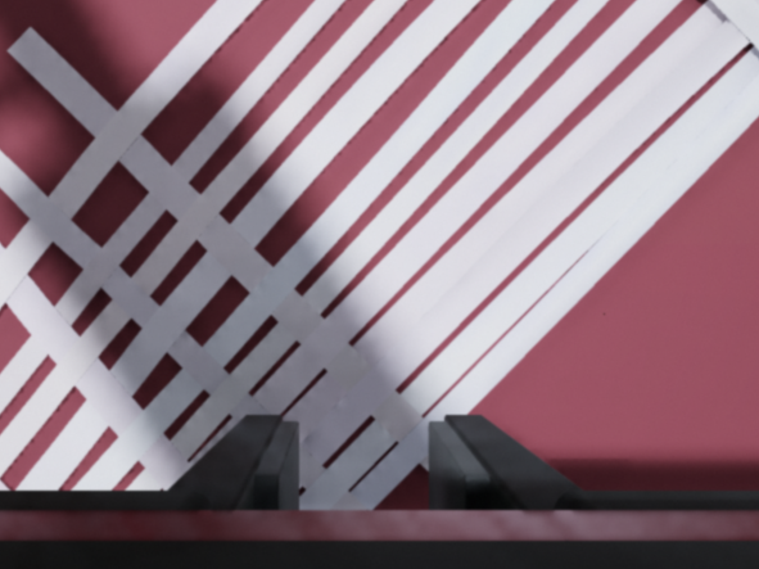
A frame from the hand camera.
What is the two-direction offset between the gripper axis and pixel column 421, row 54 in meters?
right 0.018 metres, up 0.102 metres

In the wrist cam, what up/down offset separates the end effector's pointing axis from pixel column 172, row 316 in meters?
up 0.029 metres

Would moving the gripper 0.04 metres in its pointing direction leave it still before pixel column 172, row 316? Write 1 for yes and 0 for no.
1

